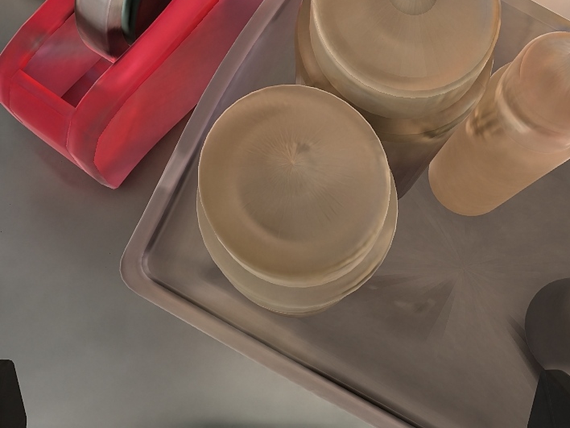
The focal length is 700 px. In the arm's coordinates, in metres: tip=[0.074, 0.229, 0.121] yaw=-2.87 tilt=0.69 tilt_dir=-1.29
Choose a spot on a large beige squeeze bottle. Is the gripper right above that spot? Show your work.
Large beige squeeze bottle: pixel (307, 222)
Spot straight below the gripper: (291, 355)
Offset right in the picture ~ 0.004 m
Offset up in the picture ~ 0.037 m
Picture right, in the arm's axes = (cos(yaw), sin(yaw)) = (cos(-2.87), sin(-2.87)) = (-0.963, -0.268)
Picture up, in the arm's axes = (-sin(yaw), cos(yaw)) = (0.268, -0.963)
Move = offset right * picture right + offset up * picture up = 0.004 * (-0.963, -0.268) + 0.037 * (0.268, -0.963) = (0.006, -0.037) m
Goal = tip + move = (0.074, 0.229) + (0.006, -0.037) = (0.080, 0.192) m
Length of the move = sqrt(0.006**2 + (-0.037)**2) = 0.037 m
Lined up (within 0.02 m)? 0.037 >= 0.02, so no
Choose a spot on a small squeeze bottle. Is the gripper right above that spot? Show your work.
Small squeeze bottle: pixel (484, 158)
Spot straight below the gripper: (291, 355)
Offset right in the picture ~ 0.074 m
Offset up in the picture ~ 0.077 m
Picture right, in the arm's axes = (cos(yaw), sin(yaw)) = (cos(-2.87), sin(-2.87)) = (-0.963, -0.268)
Picture up, in the arm's axes = (-sin(yaw), cos(yaw)) = (0.268, -0.963)
Move = offset right * picture right + offset up * picture up = 0.074 * (-0.963, -0.268) + 0.077 * (0.268, -0.963) = (-0.051, -0.094) m
Goal = tip + move = (0.074, 0.229) + (-0.051, -0.094) = (0.023, 0.135) m
Length of the move = sqrt((-0.051)**2 + (-0.094)**2) = 0.107 m
Lined up (within 0.02 m)? 0.107 >= 0.02, so no
